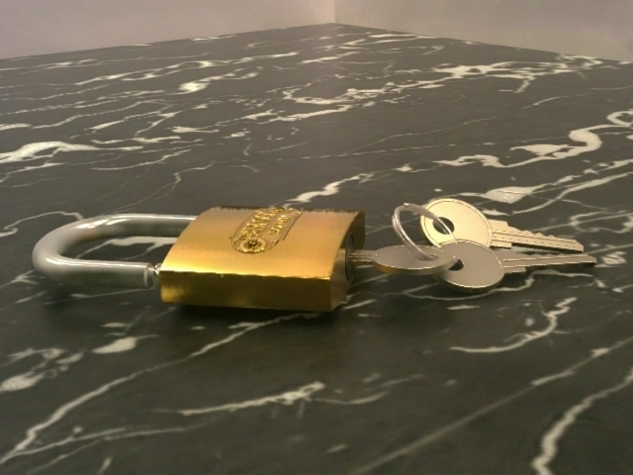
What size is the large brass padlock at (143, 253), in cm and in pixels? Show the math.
True size ≈ 7.8 cm
Endpoints: (33, 249), (348, 261)
Apparent size = sqrt((348 - 33)^2 + (261 - 249)^2) = 315 px
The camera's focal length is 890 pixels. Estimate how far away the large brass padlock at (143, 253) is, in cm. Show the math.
Distance = focal length * true size / apparent size = 890 * 7.8 / 315 = 22.0 cm
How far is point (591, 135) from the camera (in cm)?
36.5
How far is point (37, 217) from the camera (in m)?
0.275
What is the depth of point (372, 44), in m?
0.625
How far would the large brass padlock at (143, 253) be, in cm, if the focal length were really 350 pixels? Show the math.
Distance = focal length * true size / apparent size = 350 * 7.8 / 315 = 8.7 cm
